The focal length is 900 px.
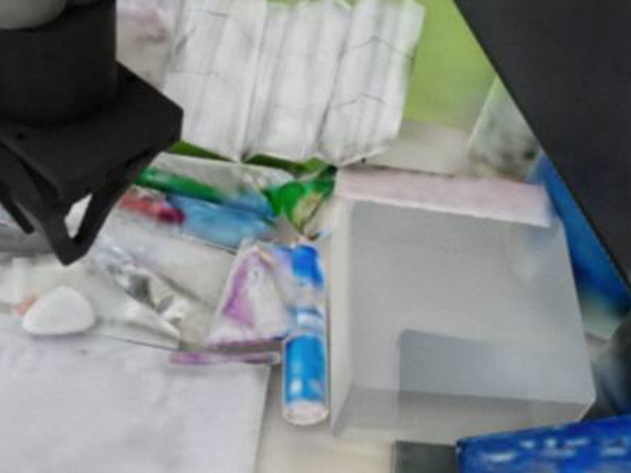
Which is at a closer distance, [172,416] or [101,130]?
[101,130]

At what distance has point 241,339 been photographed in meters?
0.483

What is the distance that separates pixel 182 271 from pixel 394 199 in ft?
0.422

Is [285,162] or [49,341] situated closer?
[49,341]

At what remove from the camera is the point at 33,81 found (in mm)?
339

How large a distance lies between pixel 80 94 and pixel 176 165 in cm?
20.5

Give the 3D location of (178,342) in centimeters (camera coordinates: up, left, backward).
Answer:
(-5.8, 7.5, -49.2)

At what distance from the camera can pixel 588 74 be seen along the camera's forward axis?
0.391m

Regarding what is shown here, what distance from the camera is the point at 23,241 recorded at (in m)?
0.504

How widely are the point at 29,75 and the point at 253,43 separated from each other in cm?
22.7

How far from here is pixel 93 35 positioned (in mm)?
337

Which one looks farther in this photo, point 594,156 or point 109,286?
point 109,286

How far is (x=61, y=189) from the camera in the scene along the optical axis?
34.4 cm

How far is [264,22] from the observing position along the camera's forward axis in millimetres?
559

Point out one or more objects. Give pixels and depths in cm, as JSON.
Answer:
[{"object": "light grey box", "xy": [507, 351], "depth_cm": 46.3}, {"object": "purple strip", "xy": [250, 359], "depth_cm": 49.0}, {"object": "white tissues", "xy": [354, 69], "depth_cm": 53.5}]

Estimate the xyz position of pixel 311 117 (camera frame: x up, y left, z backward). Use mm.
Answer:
(70, 3, -533)

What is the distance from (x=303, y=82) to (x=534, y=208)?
0.509ft

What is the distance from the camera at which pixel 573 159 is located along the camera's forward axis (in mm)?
408
